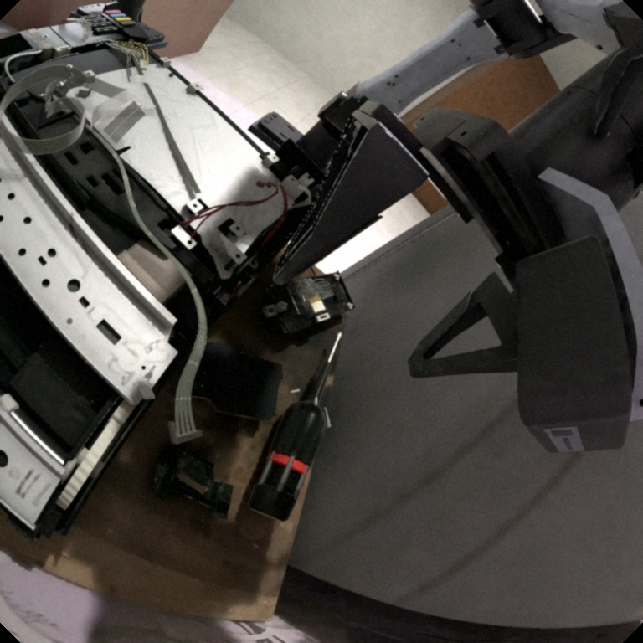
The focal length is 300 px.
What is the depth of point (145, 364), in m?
0.15
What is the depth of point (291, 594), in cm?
30.5
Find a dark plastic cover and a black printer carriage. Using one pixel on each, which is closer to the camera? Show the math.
Dark plastic cover: pixel (247, 376), depth ≈ 25.2 cm
Black printer carriage: pixel (332, 300), depth ≈ 35.9 cm
Compare the depths: 25.2 < 35.9
Closer to the camera: dark plastic cover
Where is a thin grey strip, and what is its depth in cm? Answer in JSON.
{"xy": [173, 145], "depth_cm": 19.9}
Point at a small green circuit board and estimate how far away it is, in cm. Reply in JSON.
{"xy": [194, 472], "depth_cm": 19.6}
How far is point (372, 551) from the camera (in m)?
0.19
